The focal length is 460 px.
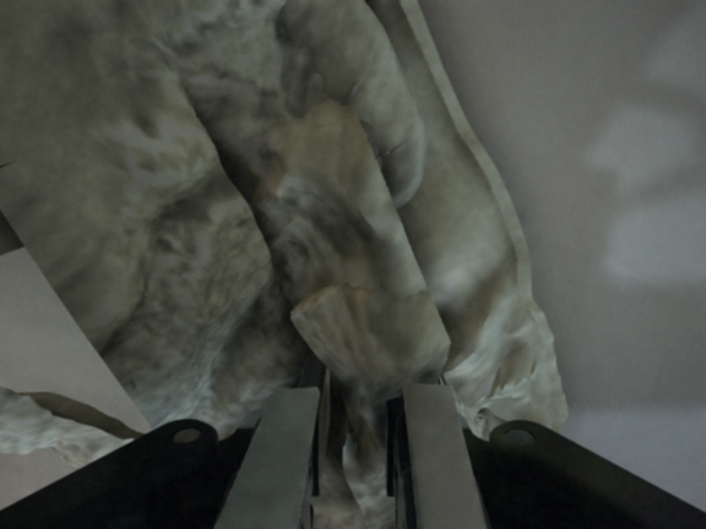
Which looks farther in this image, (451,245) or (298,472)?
(451,245)

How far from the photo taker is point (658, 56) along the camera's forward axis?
0.15 metres

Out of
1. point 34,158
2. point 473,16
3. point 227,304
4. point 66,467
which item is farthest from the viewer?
point 66,467

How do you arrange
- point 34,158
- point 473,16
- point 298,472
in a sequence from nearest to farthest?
point 298,472
point 34,158
point 473,16

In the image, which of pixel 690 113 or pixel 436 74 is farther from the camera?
pixel 690 113

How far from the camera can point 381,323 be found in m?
0.11

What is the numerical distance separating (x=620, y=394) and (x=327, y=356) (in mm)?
119

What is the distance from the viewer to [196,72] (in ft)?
0.38

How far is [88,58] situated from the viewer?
0.10 metres

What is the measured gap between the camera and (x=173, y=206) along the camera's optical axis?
4.25 inches

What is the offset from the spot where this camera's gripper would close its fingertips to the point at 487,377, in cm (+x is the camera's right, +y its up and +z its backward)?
(3.8, 0.5, 1.1)

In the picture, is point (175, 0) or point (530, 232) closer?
point (175, 0)

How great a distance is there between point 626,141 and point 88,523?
0.578ft

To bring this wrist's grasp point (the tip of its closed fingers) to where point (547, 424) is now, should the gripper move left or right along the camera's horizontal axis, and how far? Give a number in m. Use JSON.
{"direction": "right", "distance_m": 0.061}

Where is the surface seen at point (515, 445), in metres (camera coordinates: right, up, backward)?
(0.031, -0.035, -0.088)

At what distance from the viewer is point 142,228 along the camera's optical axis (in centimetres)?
10.3

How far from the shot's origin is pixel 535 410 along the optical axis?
145 mm

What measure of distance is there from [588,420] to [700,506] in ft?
0.20

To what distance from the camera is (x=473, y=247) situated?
0.405 feet

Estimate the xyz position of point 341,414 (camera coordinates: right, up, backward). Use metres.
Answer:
(-0.003, -0.041, -0.124)

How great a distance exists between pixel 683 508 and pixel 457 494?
38mm

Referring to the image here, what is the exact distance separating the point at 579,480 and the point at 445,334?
1.66 inches

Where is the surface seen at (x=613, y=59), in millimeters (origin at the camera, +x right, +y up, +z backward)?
(85, 67, -148)

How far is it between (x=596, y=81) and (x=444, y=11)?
5.5 centimetres

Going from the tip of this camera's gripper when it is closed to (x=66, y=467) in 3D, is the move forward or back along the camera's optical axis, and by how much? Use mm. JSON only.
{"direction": "forward", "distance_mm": 29}

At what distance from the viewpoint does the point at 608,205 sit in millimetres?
157

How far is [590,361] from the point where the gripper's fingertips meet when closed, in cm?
8.9
